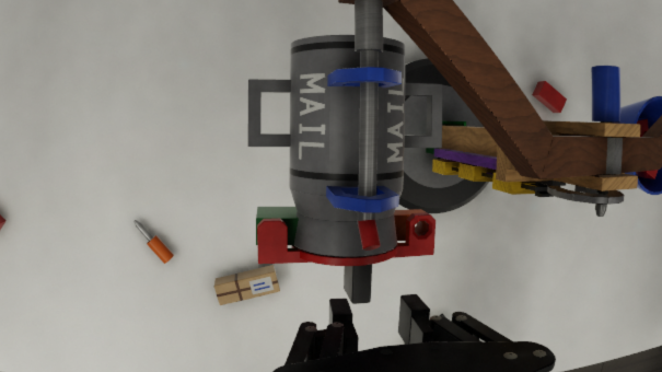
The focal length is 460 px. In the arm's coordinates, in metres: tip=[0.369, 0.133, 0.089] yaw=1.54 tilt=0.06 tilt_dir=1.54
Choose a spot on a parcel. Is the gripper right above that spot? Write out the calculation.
Parcel: at (257, 286)
Spot straight below the gripper: (356, 291)
Offset right in the image: about -0.043 m
Offset up in the image: about -0.083 m
Image right, in the arm's axes = (cos(yaw), sin(yaw)) = (cos(1.54), sin(1.54)) = (0.031, 1.000)
Image up, in the arm's axes = (-sin(yaw), cos(yaw)) = (-1.000, 0.031)
Move = offset right * image right + offset up * image up = -0.043 * (0.031, 1.000) + (-0.083) * (-1.000, 0.031) = (0.082, -0.046) m
Target = tip + move = (0.369, 0.133) + (0.082, -0.046) = (0.451, 0.087) m
Distance to move = sqrt(0.082^2 + (-0.046)^2) = 0.094 m
Lined up (within 0.02 m)? 0.094 >= 0.02, so no
